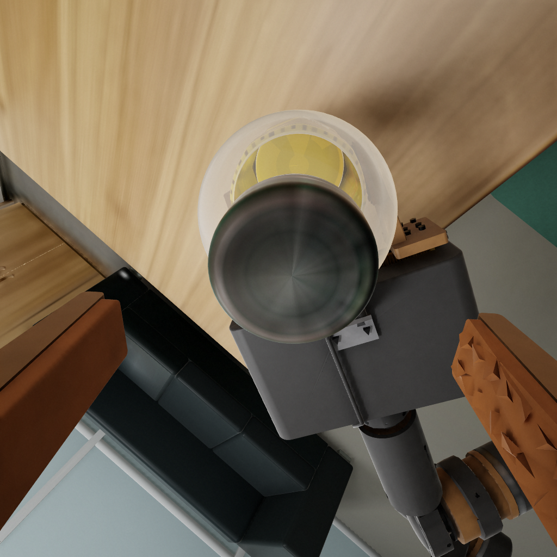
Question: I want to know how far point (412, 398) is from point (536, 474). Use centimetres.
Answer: ~18.7 cm.

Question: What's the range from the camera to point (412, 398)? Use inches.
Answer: ~8.6 in.

